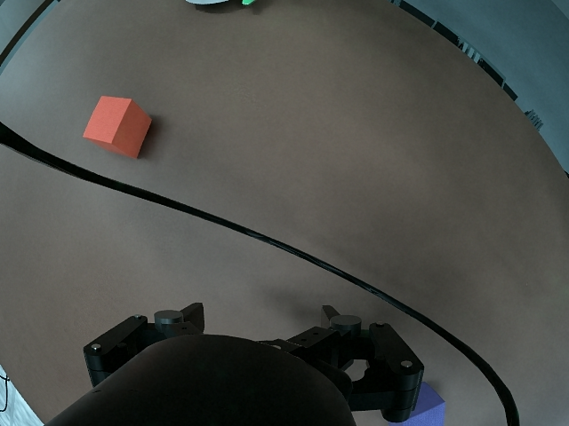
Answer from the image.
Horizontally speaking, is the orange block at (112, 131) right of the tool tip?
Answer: no
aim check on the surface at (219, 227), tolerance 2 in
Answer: no
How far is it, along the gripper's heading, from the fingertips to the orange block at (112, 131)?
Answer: about 4 cm
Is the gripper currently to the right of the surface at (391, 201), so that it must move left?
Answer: no
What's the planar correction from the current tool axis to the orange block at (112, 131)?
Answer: left 19 cm, then up 18 cm
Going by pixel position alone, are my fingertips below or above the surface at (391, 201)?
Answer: below
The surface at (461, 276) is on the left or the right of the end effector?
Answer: right
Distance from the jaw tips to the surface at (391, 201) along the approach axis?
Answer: about 10 cm
